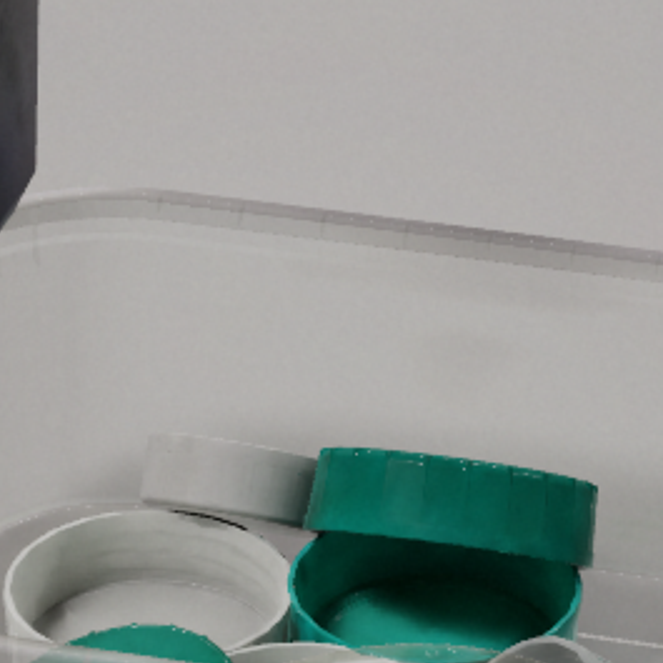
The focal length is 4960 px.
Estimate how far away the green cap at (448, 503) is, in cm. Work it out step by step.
Actual span: about 3.9 cm
Edges: (313, 486), (595, 523)
Apparent span = sqrt((595 - 313)^2 + (523 - 486)^2) = 284 px
Depth = focal length * actual span / apparent span = 4960 * 3.9 / 284 = 68.1 cm
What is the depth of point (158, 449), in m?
0.698
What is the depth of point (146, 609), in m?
0.696
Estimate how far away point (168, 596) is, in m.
0.699
